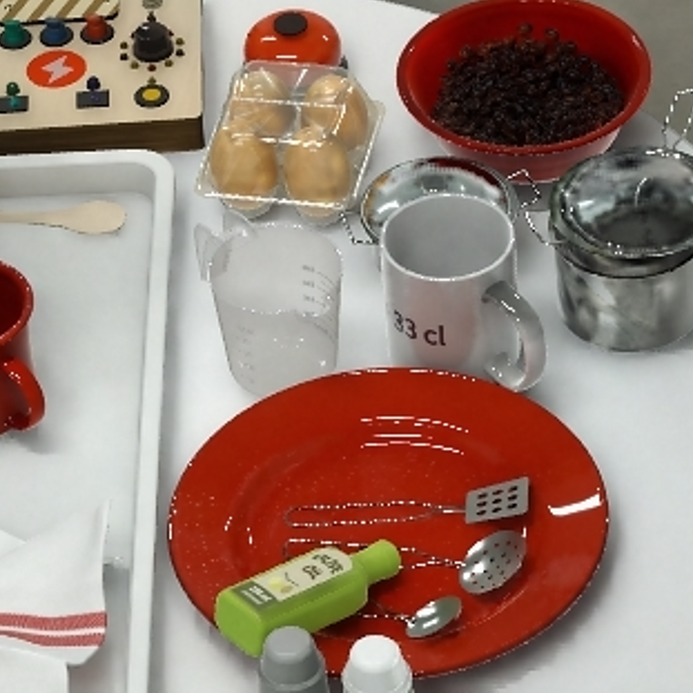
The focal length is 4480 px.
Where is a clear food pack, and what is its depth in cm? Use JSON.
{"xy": [255, 166], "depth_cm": 283.3}
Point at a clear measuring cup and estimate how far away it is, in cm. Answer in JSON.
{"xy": [279, 284], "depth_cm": 276.5}
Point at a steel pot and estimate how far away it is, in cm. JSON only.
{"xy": [682, 295], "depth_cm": 272.3}
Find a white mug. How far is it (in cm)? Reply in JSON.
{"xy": [460, 272], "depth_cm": 276.8}
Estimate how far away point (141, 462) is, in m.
2.67
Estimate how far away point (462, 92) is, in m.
2.90
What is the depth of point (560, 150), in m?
2.81
